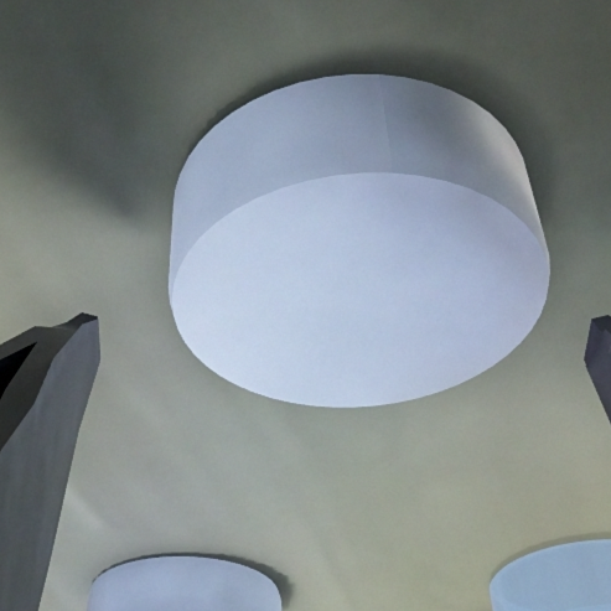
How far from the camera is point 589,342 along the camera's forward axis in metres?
0.086

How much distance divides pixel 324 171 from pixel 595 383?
32 mm

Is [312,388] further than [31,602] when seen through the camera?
Yes

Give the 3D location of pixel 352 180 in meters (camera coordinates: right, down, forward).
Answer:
(0.004, -0.010, 0.072)

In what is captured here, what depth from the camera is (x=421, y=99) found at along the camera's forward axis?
0.077 metres

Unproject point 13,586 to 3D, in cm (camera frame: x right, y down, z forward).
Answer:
(-1.9, 1.8, 6.0)

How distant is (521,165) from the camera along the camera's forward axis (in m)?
0.083

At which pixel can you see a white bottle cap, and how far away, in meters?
[319, 274], 0.080 meters

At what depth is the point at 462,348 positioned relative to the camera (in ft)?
0.293

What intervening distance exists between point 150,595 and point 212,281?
8.8 cm

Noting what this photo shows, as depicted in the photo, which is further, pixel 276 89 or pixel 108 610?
pixel 108 610

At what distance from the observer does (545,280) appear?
8.2 cm

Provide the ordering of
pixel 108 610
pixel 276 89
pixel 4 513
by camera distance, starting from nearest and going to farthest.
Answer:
pixel 4 513, pixel 276 89, pixel 108 610

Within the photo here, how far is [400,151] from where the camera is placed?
0.238ft

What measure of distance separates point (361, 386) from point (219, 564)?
2.94 inches

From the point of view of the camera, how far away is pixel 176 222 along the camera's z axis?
0.083 m

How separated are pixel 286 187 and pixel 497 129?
0.021 meters

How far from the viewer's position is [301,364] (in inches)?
3.56
